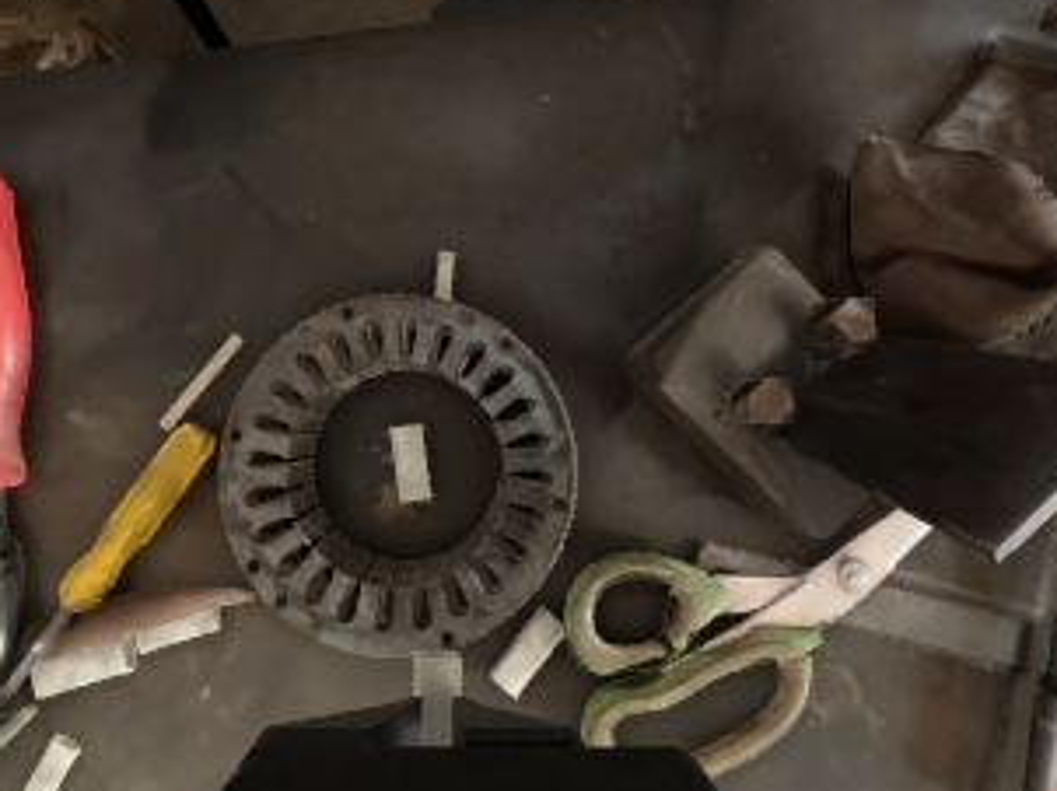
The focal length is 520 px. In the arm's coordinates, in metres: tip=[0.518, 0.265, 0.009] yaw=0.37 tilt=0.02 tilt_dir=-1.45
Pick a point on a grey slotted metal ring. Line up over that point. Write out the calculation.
Grey slotted metal ring: at (386, 621)
Going straight down, the gripper lands at: (447, 634)
Gap right in the picture: about -0.022 m
Gap up in the picture: about 0.013 m
Picture right, in the arm's axes = (cos(yaw), sin(yaw)) = (cos(0.37), sin(0.37)) = (0.932, 0.362)
Picture up, in the arm's axes = (-sin(yaw), cos(yaw)) = (-0.362, 0.932)
Move = gap right * picture right + gap up * picture up = -0.022 * (0.932, 0.362) + 0.013 * (-0.362, 0.932) = (-0.025, 0.004) m
Target = tip + move = (0.518, 0.265) + (-0.025, 0.004) = (0.493, 0.269) m
Distance to move = sqrt((-0.025)^2 + 0.004^2) = 0.025 m
Lined up already (within 0.02 m)? 0.025 >= 0.02, so no
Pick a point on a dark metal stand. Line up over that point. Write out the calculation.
Dark metal stand: at (719, 355)
Going straight down, the gripper lands at: (447, 634)
Gap right in the picture: about 0.104 m
Gap up in the picture: about 0.111 m
Picture right, in the arm's axes = (cos(yaw), sin(yaw)) = (cos(0.37), sin(0.37)) = (0.932, 0.362)
Picture up, in the arm's axes = (-sin(yaw), cos(yaw)) = (-0.362, 0.932)
Move = gap right * picture right + gap up * picture up = 0.104 * (0.932, 0.362) + 0.111 * (-0.362, 0.932) = (0.057, 0.141) m
Target = tip + move = (0.518, 0.265) + (0.057, 0.141) = (0.575, 0.406) m
Distance to move = sqrt(0.057^2 + 0.141^2) = 0.152 m
Lined up already (within 0.02 m)? 0.152 >= 0.02, so no
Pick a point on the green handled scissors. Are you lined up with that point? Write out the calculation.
Green handled scissors: at (785, 603)
Going straight down, the gripper lands at: (447, 634)
Gap right in the picture: about 0.132 m
Gap up in the picture: about 0.015 m
Picture right, in the arm's axes = (cos(yaw), sin(yaw)) = (cos(0.37), sin(0.37)) = (0.932, 0.362)
Picture up, in the arm's axes = (-sin(yaw), cos(yaw)) = (-0.362, 0.932)
Move = gap right * picture right + gap up * picture up = 0.132 * (0.932, 0.362) + 0.015 * (-0.362, 0.932) = (0.118, 0.062) m
Target = tip + move = (0.518, 0.265) + (0.118, 0.062) = (0.636, 0.327) m
Distance to move = sqrt(0.118^2 + 0.062^2) = 0.133 m
Lined up (within 0.02 m)? 0.133 >= 0.02, so no
